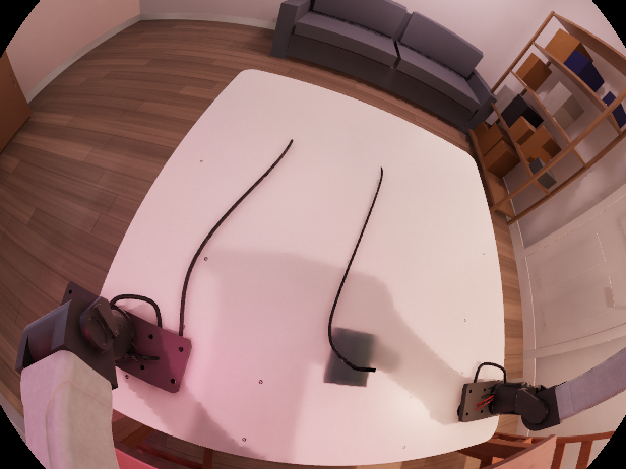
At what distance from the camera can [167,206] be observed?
31.4 centimetres

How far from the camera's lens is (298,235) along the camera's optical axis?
349mm

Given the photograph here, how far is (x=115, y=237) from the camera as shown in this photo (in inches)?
37.22

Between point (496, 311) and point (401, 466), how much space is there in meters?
1.080

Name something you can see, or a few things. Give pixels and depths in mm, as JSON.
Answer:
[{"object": "chair", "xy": [209, 452], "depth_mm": 631}]

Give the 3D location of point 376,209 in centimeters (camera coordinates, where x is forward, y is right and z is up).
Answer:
(40.6, 10.7, 4.2)

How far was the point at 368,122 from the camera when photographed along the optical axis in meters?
0.517

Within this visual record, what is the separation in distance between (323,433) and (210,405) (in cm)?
14.0

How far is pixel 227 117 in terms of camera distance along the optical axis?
16.43 inches

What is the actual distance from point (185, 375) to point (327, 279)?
0.728ft

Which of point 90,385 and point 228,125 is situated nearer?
point 90,385

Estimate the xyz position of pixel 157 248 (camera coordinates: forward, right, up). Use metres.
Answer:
(0.286, -0.208, -0.019)

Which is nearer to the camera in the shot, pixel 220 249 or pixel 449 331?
pixel 220 249

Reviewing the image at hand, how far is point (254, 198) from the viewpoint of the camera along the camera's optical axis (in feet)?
1.169

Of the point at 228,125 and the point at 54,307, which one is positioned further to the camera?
the point at 54,307

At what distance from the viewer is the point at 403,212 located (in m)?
0.420

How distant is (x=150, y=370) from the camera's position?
210mm

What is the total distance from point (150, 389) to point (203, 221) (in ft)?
0.765
